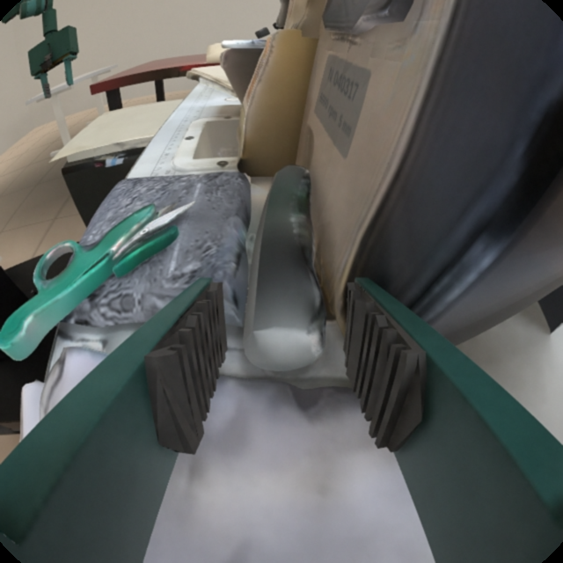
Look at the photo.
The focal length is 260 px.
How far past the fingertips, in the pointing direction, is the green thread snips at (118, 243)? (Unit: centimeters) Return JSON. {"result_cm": 2.8}
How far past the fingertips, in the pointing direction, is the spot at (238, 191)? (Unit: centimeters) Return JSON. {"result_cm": 8.0}
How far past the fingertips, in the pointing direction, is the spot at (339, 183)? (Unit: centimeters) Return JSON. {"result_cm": 3.2}
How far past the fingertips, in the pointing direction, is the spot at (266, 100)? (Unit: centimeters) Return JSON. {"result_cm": 8.2}
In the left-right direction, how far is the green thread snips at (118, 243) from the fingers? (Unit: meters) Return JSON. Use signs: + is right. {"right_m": -0.073}
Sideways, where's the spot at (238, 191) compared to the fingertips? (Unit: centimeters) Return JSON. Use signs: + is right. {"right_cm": -2.5}
